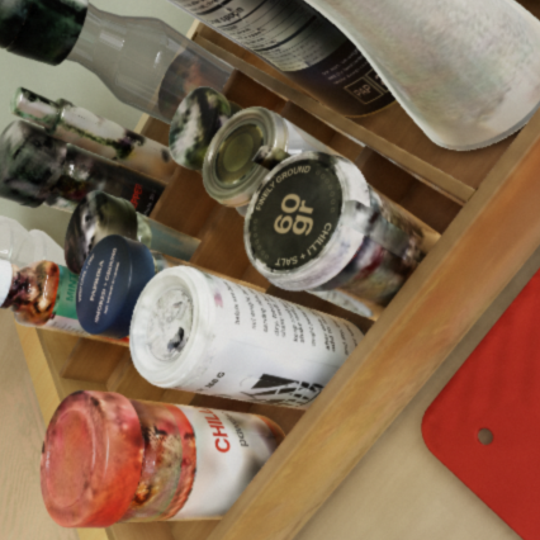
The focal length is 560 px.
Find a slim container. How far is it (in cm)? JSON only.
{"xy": [71, 123], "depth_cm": 33.6}
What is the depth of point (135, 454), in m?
0.23
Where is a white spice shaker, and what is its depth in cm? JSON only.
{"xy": [232, 321], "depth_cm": 21.3}
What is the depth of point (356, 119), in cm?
31.7
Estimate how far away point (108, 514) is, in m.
0.22
